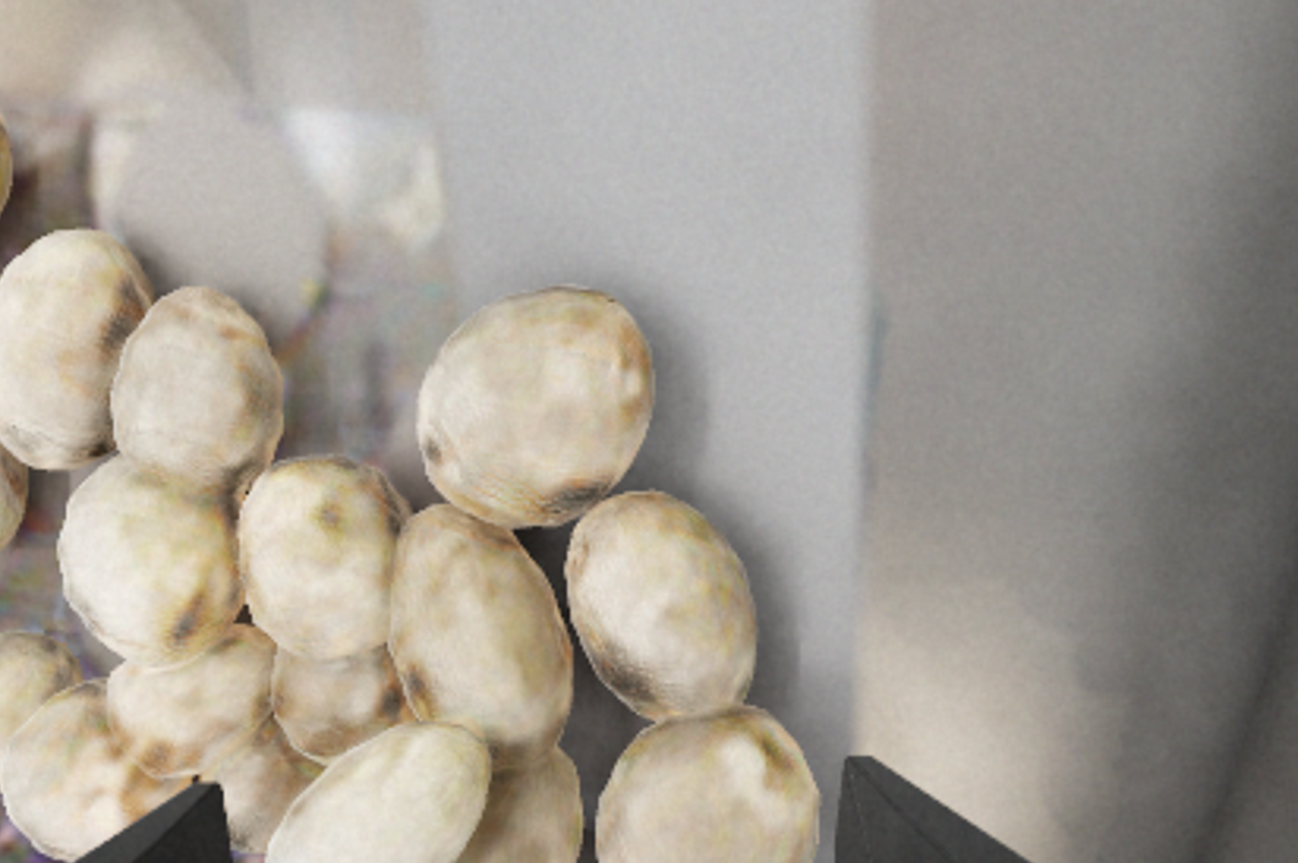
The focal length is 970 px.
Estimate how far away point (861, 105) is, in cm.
19.0
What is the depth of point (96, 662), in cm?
28.2
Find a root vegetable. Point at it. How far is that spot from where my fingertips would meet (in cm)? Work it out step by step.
Where the fingertips would meet: pixel (533, 815), depth: about 10.7 cm
Root vegetable: pixel (518, 433), depth: about 18.6 cm
Ahead = object depth - fingertip depth = 18.6 - 10.7 = 7.9 cm
Right of the fingertips: about -0.5 cm
Down from the fingertips: about -3.9 cm
Distance = sqrt(ahead^2 + right^2 + down^2) = sqrt(7.9^2 + (-0.5)^2 + (-3.9)^2) = 8.8 cm
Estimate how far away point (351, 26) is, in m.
0.20
